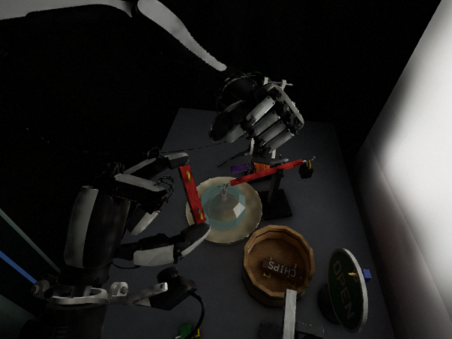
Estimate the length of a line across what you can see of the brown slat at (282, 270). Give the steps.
Real size: about 8.5 cm
Edges: (262, 263), (301, 277)
Size in the image = sqrt((301 - 262)^2 + (277 - 263)^2) = 41 px
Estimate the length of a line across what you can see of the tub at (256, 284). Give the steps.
Real size: about 16.1 cm
Edges: (254, 299), (298, 233)
Size in the image = sqrt((298 - 254)^2 + (299 - 233)^2) = 79 px
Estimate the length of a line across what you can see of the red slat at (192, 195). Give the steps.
Real size: about 8.3 cm
Edges: (183, 165), (200, 222)
Size in the image = sqrt((200 - 183)^2 + (222 - 165)^2) = 59 px
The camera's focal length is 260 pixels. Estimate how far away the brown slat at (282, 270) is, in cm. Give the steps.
Distance from the camera = focal length * real size / size in the image = 260 * 8.5 / 41 = 53.9 cm
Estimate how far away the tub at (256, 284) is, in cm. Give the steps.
Distance from the camera = focal length * real size / size in the image = 260 * 16.1 / 79 = 53.0 cm
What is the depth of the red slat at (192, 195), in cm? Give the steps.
Distance from the camera = focal length * real size / size in the image = 260 * 8.3 / 59 = 36.6 cm
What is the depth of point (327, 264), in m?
0.618
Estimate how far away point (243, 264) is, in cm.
52.7
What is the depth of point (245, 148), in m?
0.880
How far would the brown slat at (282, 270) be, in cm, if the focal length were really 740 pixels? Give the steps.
Distance from the camera = focal length * real size / size in the image = 740 * 8.5 / 41 = 153.4 cm
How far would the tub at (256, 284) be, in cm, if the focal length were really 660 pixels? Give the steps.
Distance from the camera = focal length * real size / size in the image = 660 * 16.1 / 79 = 134.5 cm
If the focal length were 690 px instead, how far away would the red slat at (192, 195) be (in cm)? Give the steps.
Distance from the camera = focal length * real size / size in the image = 690 * 8.3 / 59 = 97.1 cm
